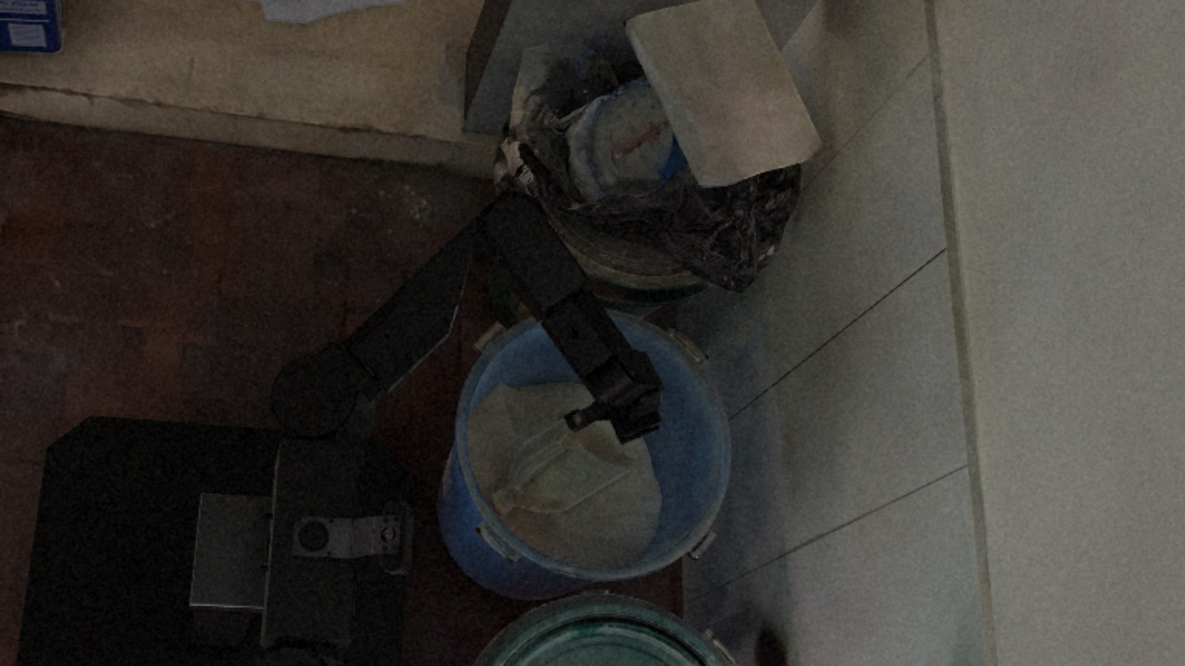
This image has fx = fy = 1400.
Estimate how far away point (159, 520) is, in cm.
233.3
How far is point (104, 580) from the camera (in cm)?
227.7
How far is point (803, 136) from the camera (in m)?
2.255
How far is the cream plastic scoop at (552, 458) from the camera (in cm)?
251.6
